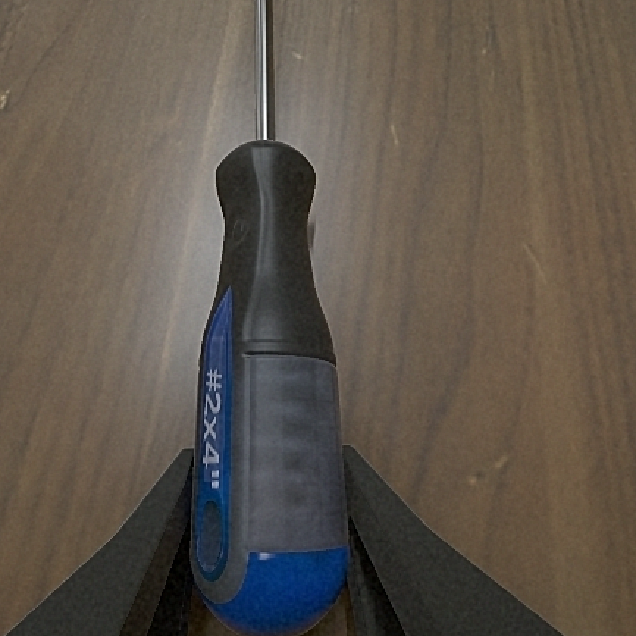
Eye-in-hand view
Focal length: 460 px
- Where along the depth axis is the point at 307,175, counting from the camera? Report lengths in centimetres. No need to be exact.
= 12
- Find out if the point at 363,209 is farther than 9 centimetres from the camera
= Yes.
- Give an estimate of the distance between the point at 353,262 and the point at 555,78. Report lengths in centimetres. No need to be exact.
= 10
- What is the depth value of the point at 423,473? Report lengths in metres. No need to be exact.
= 0.13
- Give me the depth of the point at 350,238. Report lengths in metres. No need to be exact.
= 0.14
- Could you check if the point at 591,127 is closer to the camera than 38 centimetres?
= Yes.
